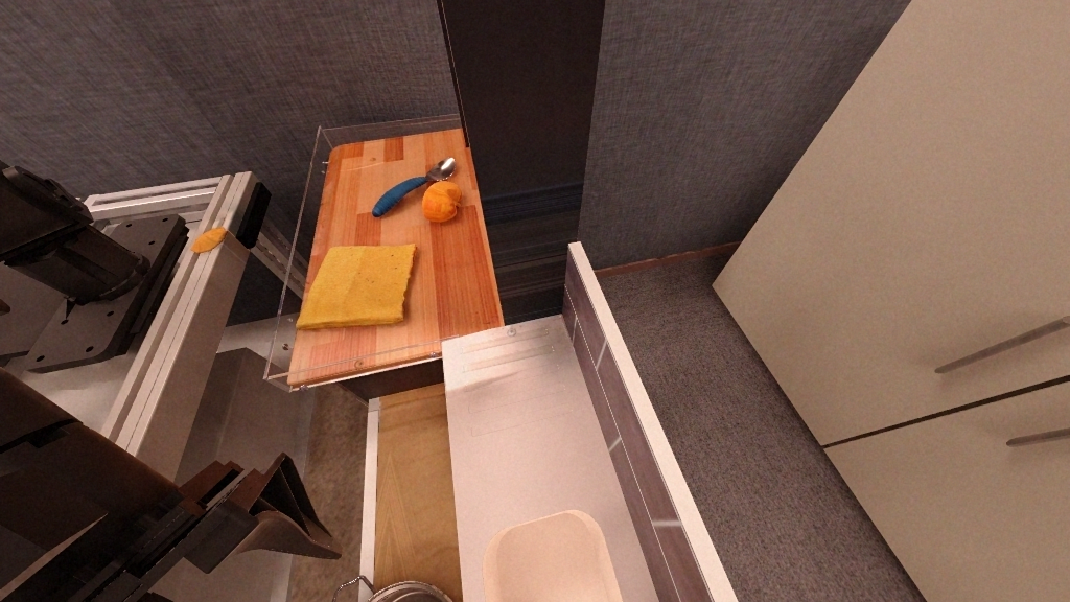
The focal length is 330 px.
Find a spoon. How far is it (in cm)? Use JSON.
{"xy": [443, 168], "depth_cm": 47.5}
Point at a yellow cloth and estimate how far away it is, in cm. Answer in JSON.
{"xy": [340, 279], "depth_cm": 35.7}
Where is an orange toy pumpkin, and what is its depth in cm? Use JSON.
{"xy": [445, 207], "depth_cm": 40.2}
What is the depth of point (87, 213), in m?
0.31
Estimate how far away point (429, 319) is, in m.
0.34
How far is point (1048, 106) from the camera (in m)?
0.35
